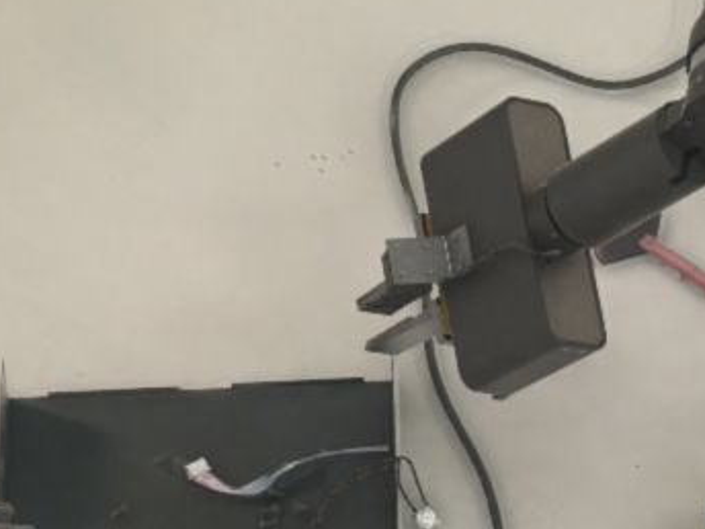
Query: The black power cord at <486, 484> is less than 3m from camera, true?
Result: Yes.
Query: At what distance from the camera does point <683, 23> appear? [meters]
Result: 2.83m.
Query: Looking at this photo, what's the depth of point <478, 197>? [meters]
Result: 2.49m.
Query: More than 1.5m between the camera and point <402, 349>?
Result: Yes.
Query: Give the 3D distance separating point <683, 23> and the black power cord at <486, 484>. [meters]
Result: 0.38m.
